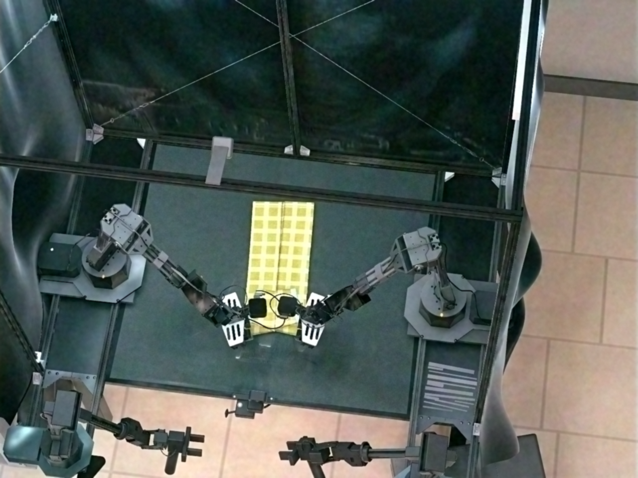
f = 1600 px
Q1. If you measured from the camera, would pixel (603, 52) or pixel (330, 322) be closer?
A1. pixel (330, 322)

Q2. If you measured from the camera, would pixel (547, 233) or pixel (298, 292) be closer?
A2. pixel (298, 292)

Q3. If you measured from the camera, would pixel (192, 465) or pixel (508, 171) be closer?
A3. pixel (508, 171)

Q4. Please tell me the depth of pixel (21, 143) as seen from the camera. (in metres) Leave out the unit.
A4. 4.02

